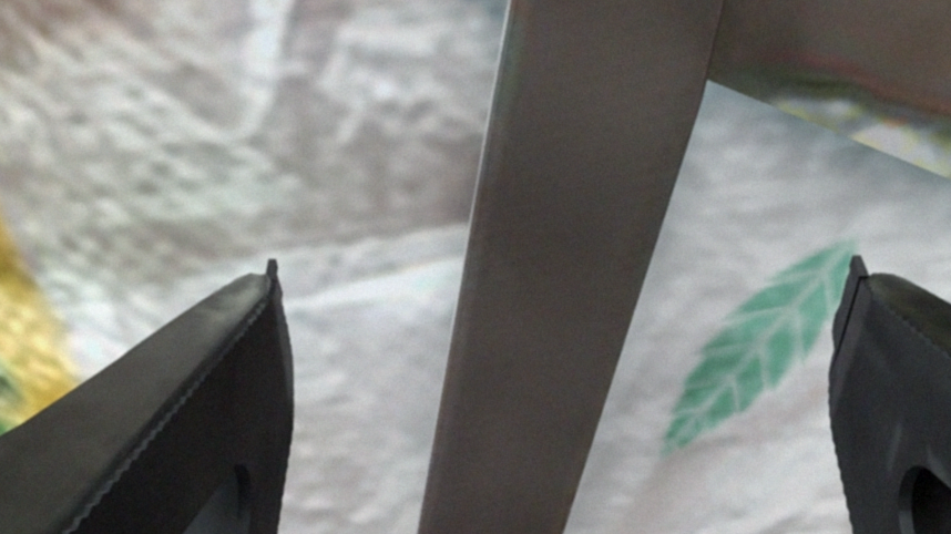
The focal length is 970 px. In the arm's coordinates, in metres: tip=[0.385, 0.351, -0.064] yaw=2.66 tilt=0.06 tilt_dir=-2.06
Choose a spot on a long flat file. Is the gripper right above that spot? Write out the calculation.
Long flat file: pixel (524, 372)
Where the gripper would land: (543, 187)
Gap right in the image ≈ -0.001 m
Gap up in the image ≈ -0.030 m
Image right, in the arm's axes = (cos(yaw), sin(yaw)) = (cos(2.66), sin(2.66)) = (-0.886, 0.463)
Image up, in the arm's axes = (-sin(yaw), cos(yaw)) = (-0.463, -0.886)
Move = gap right * image right + gap up * image up = -0.001 * (-0.886, 0.463) + (-0.030) * (-0.463, -0.886) = (0.015, 0.026) m
Target = tip + move = (0.385, 0.351) + (0.015, 0.026) = (0.400, 0.377) m
Distance to move = sqrt(0.015^2 + 0.026^2) = 0.030 m
Lined up (within 0.02 m)? 0.030 >= 0.02, so no
